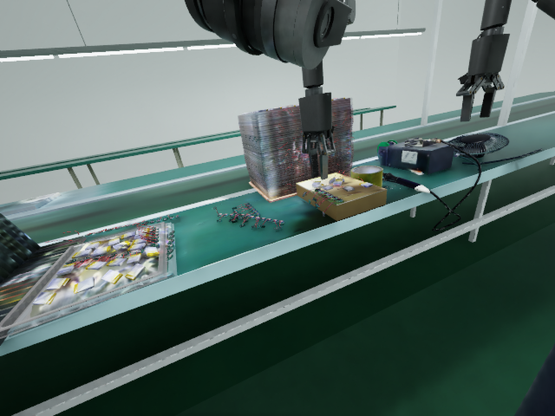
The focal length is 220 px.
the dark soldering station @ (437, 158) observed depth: 0.67 m
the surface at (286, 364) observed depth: 0.94 m
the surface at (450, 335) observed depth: 0.95 m
